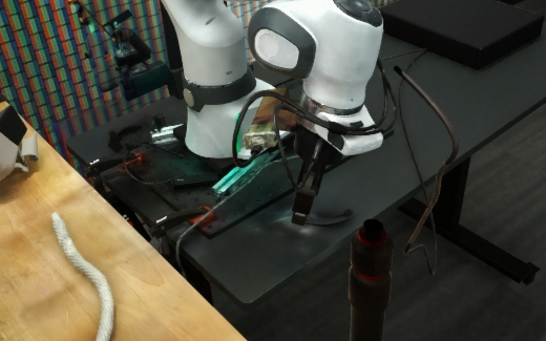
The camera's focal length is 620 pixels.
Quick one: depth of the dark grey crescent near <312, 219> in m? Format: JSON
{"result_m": 1.03}
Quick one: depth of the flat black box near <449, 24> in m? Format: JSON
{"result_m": 1.52}
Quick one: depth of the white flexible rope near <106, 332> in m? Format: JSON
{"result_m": 0.87}
